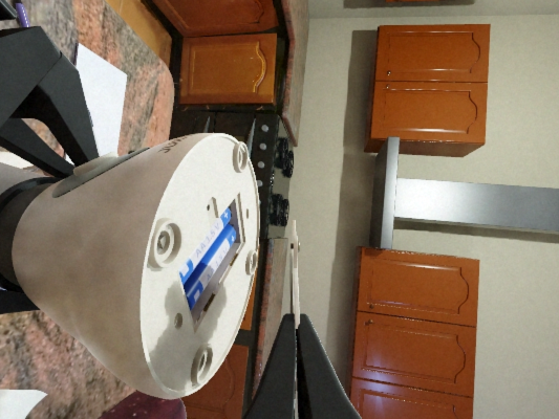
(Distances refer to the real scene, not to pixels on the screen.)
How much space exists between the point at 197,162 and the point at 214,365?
0.09 meters

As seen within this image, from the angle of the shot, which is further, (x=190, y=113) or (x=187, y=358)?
(x=190, y=113)

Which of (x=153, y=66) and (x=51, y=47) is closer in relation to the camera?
(x=51, y=47)

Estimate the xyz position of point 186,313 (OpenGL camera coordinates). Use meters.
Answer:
(-0.033, -0.037, -0.101)

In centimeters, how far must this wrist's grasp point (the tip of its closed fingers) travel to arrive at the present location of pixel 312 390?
3.5

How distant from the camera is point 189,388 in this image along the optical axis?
4.26 inches

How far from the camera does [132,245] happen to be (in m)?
0.07

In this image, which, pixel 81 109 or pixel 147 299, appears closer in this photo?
pixel 147 299

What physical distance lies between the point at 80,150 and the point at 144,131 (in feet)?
1.67

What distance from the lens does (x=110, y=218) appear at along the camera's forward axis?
0.267 ft

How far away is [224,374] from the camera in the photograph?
177.5 centimetres

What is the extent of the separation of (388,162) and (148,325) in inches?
76.63

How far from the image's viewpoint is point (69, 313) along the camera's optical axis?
9.1 centimetres

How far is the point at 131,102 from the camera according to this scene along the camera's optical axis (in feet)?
1.77

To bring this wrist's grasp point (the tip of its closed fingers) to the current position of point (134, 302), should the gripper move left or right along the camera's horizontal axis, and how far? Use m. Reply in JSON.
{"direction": "left", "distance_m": 0.043}

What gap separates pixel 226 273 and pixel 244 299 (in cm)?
3.6

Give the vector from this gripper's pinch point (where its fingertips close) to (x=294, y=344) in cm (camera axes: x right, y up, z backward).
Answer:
(-0.1, 0.4, 2.0)

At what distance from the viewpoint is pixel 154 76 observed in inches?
23.57

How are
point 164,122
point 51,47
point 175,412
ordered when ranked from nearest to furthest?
point 51,47 → point 175,412 → point 164,122

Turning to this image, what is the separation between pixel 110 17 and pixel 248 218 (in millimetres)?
525

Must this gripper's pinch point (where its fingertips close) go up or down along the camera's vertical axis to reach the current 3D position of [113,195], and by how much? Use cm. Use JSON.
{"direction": "up", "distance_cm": 4.2}

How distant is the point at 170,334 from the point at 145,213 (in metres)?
0.04

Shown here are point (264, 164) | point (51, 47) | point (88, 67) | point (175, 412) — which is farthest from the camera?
point (264, 164)

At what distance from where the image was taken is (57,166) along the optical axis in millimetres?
148

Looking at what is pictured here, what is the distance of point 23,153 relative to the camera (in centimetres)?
14.0

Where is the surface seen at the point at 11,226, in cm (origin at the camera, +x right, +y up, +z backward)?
(-11.0, -0.7, -11.9)

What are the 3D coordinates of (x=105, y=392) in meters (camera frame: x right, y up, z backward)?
(-0.327, -0.344, -0.539)
